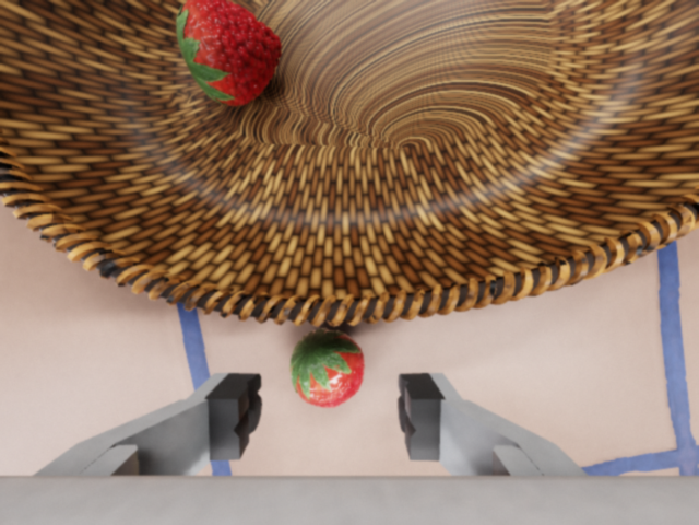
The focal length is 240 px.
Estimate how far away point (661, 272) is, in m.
0.121
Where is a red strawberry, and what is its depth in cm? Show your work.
Pixel: (329, 361)
Edges: (290, 361), (363, 375)
Size in pixels = √((363 − 290)² + (375 − 361)²) = 74 px
Real size ≈ 3.0 cm
Depth = focal length × real size / size in pixels = 240 × 3.0 / 74 = 9.7 cm
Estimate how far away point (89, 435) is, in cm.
12.5
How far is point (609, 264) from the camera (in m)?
0.077
